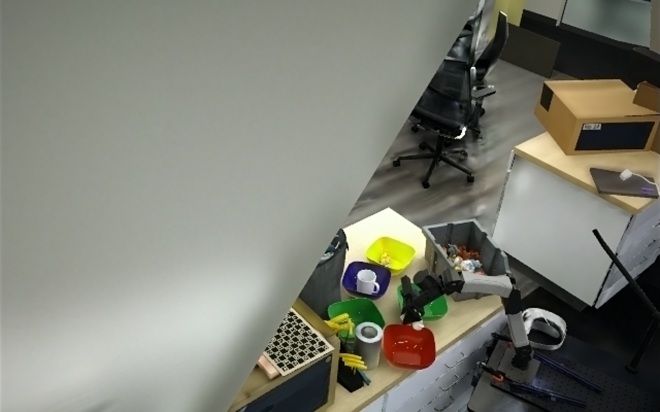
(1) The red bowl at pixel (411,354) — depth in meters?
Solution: 2.33
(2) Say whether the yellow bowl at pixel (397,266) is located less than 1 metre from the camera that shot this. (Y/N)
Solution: N
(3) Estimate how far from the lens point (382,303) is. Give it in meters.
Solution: 2.56
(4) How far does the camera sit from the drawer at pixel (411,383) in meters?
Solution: 2.33
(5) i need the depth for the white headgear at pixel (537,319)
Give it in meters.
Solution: 2.57
